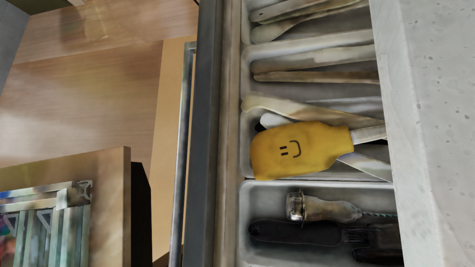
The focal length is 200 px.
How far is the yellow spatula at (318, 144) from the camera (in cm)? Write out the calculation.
Physical size ≈ 5.8 cm
Edges: (314, 120), (323, 170)
Apparent size = √((323 - 314)² + (170 - 120)²) = 51 px
Depth = focal length × physical size / apparent size = 200 × 5.8 / 51 = 22.7 cm
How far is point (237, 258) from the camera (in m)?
0.230
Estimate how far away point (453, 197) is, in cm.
10.4
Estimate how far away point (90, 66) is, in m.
1.471
